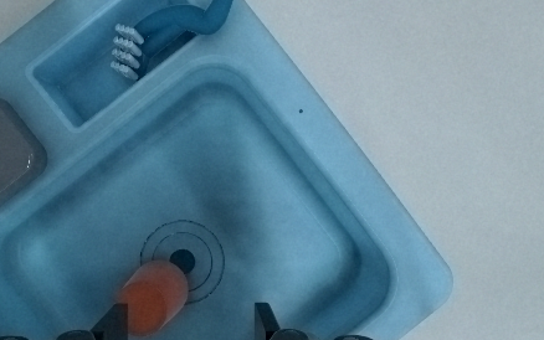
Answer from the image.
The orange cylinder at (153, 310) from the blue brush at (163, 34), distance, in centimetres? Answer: 15.3 centimetres or so.
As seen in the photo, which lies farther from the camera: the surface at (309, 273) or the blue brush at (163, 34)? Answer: Looks like the surface at (309, 273).
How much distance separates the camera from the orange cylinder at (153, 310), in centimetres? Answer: Around 20.7 centimetres.
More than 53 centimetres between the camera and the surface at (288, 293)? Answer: No.
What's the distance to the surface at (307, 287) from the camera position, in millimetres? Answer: It's roughly 274 millimetres from the lens.
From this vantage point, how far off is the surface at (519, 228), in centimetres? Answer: It's roughly 34.5 centimetres from the lens.
